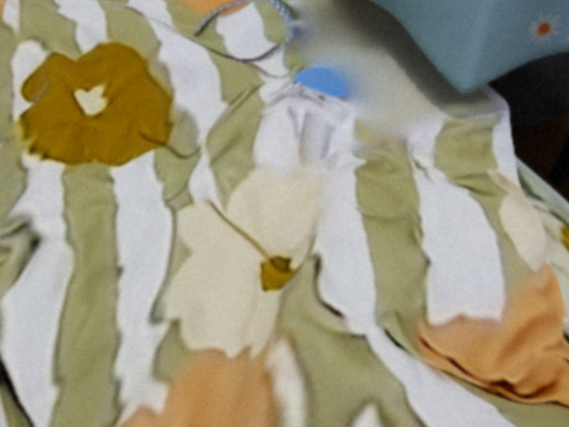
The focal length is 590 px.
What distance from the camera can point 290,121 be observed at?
754 millimetres

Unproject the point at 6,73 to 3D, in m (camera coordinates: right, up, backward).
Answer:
(-0.437, 0.220, -0.868)

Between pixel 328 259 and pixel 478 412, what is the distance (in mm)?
184

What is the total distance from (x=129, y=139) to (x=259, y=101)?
188mm

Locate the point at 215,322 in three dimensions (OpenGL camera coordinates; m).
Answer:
(-0.071, -0.110, -0.604)

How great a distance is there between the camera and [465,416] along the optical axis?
1.670ft

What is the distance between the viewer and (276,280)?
0.654m

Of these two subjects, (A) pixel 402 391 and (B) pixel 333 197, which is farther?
(B) pixel 333 197

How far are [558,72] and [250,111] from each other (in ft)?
3.062

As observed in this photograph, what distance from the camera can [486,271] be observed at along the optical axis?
61.0 cm

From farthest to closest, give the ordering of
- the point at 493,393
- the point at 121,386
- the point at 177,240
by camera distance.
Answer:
the point at 177,240, the point at 121,386, the point at 493,393

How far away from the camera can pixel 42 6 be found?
0.943 meters

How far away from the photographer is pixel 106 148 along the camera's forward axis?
2.629 feet

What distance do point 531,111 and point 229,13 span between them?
2.451ft

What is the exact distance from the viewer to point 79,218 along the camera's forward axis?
2.261ft

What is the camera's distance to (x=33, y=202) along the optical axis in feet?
2.313

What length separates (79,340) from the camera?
0.609 meters

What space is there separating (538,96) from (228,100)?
854 millimetres

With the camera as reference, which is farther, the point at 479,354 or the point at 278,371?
the point at 479,354

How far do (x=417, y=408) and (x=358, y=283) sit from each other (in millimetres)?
123

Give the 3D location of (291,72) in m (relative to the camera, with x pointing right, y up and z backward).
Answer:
(0.009, 0.208, -0.869)

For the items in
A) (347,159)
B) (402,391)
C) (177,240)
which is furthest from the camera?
(347,159)

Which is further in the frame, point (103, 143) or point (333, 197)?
point (103, 143)
